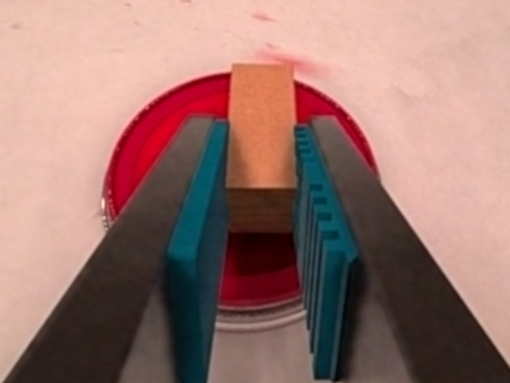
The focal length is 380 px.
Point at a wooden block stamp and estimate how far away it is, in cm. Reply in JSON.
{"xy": [270, 104], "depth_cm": 8.6}
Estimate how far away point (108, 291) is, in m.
0.033
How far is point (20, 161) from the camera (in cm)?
12.4
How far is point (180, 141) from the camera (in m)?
0.066
